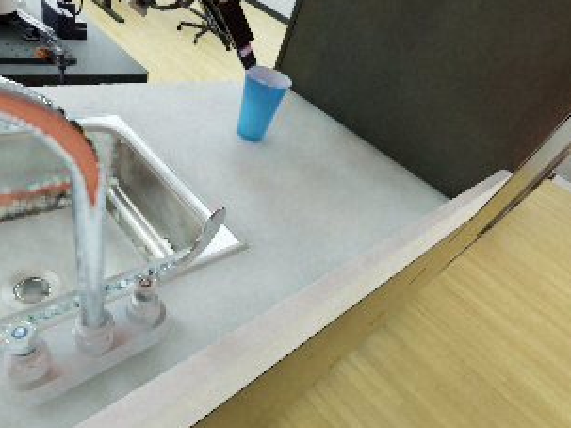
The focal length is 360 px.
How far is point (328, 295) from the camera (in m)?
0.318
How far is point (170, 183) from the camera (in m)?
0.534
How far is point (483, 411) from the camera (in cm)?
147.8
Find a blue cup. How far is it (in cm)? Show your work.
Location: (259, 115)
Edge pixels: (238, 135), (273, 69)
Apparent size = sqrt((273 - 238)^2 + (135 - 69)^2) = 75 px
Real size ≈ 13.5 cm
Distance from the camera = focal length * real size / apparent size = 360 * 13.5 / 75 = 64.8 cm
